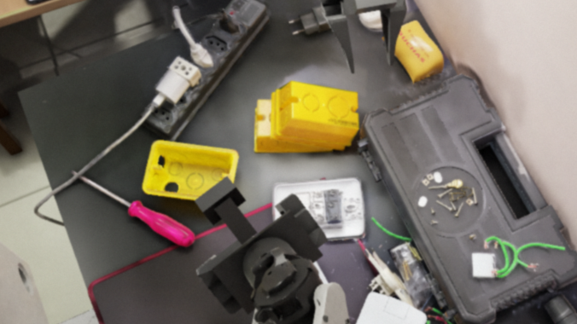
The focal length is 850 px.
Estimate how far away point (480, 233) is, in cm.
107.8
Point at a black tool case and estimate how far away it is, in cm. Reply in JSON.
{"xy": [444, 119], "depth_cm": 113.9}
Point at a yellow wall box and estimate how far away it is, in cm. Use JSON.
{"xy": [335, 114], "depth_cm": 111.9}
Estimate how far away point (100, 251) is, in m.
1.117
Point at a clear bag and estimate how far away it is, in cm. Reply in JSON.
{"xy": [406, 265], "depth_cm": 111.2}
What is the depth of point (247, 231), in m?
0.880
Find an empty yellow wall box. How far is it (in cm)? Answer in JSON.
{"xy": [201, 164], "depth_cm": 116.6}
